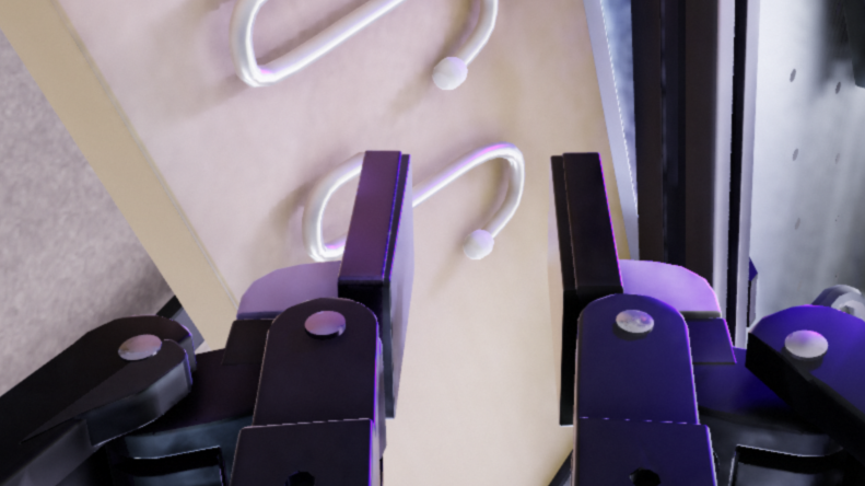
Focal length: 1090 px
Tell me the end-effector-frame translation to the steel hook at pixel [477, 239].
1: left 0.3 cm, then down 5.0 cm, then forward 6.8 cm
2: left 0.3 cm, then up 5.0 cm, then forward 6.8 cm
1: left 0.3 cm, then down 5.0 cm, then forward 6.8 cm
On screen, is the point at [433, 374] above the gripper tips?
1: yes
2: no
2: no
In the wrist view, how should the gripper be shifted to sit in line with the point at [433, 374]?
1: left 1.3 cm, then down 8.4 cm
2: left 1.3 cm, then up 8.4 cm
1: left 1.3 cm, then down 8.4 cm
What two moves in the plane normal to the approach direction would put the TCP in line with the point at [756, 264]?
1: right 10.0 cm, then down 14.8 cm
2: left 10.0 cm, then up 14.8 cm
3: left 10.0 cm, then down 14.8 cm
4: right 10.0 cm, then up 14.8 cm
1: right 10.0 cm, then down 14.8 cm
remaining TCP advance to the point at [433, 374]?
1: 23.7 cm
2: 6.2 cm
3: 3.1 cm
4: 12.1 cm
2: 6.2 cm
